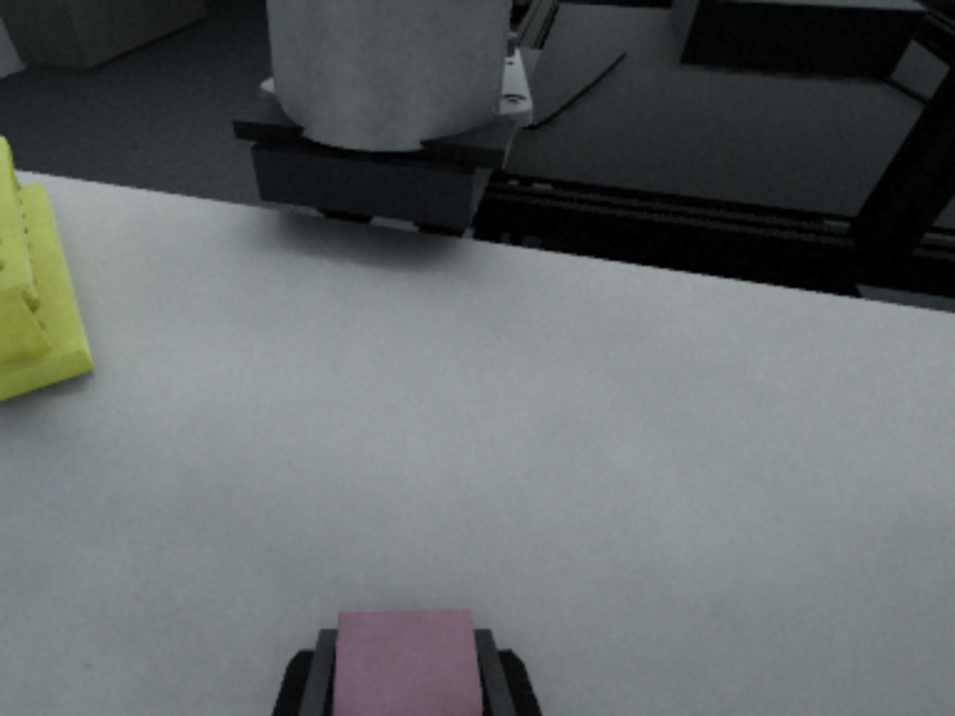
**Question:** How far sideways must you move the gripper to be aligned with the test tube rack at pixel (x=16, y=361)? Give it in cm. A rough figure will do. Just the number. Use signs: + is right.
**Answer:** -18

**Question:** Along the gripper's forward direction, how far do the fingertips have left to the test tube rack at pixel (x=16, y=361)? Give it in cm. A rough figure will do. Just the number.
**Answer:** 12

